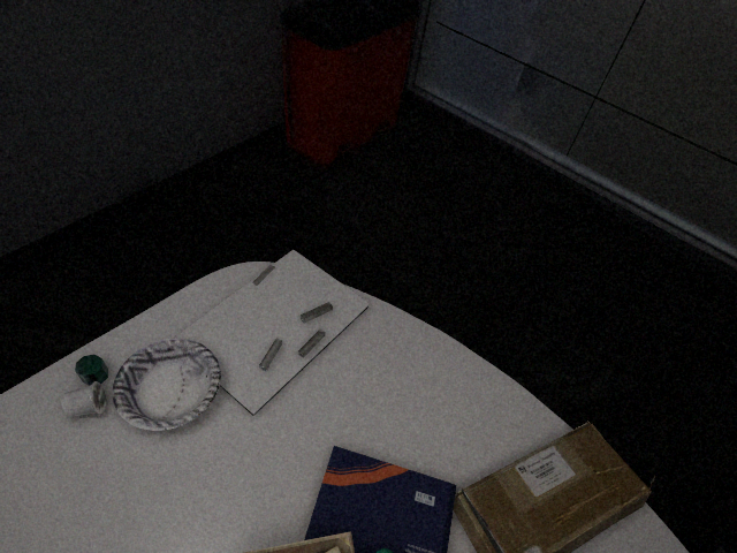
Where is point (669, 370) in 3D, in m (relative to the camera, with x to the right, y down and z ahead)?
(1.131, 0.353, 1.855)

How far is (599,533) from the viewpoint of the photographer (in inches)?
28.33

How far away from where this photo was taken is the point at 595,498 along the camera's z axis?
2.260ft

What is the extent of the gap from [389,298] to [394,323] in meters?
1.008

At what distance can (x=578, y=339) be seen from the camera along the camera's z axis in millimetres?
1903

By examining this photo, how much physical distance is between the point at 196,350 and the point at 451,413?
0.429 meters

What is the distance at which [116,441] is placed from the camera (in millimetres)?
723

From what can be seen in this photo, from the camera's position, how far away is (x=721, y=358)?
75.59 inches

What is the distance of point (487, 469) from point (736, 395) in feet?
5.192

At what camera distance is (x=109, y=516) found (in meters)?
0.660

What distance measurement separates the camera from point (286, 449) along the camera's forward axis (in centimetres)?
74.5

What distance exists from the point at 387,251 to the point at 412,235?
6.26 inches

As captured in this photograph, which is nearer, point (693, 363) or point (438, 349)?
point (438, 349)

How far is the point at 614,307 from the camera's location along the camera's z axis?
6.661 feet

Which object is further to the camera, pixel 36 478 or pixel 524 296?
pixel 524 296

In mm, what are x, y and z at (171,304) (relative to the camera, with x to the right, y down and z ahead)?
(-355, 51, 888)

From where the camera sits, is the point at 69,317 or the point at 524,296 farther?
the point at 524,296
